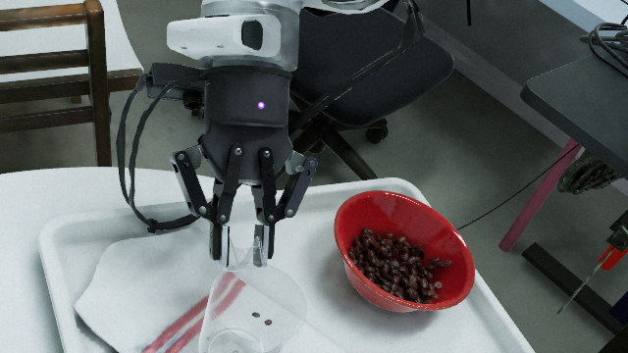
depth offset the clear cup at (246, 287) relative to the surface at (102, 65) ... -65 centimetres
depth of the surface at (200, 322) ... 63 centimetres
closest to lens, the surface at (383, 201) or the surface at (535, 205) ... the surface at (383, 201)
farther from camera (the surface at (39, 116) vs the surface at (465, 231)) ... the surface at (465, 231)
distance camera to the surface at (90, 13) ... 116 centimetres
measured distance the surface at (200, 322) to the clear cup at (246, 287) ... 7 centimetres
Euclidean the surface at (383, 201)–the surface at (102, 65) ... 70 centimetres
